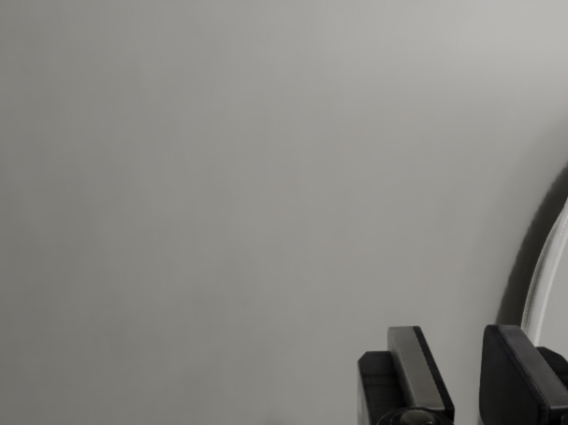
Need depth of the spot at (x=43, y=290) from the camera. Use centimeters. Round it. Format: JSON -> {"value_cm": 14}
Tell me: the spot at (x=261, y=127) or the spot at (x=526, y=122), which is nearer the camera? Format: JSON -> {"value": "spot at (x=261, y=127)"}
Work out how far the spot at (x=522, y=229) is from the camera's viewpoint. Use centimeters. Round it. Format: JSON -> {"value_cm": 32}
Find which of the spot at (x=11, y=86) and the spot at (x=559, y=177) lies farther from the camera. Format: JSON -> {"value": "spot at (x=559, y=177)"}
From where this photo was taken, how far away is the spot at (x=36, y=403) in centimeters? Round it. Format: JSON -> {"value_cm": 15}
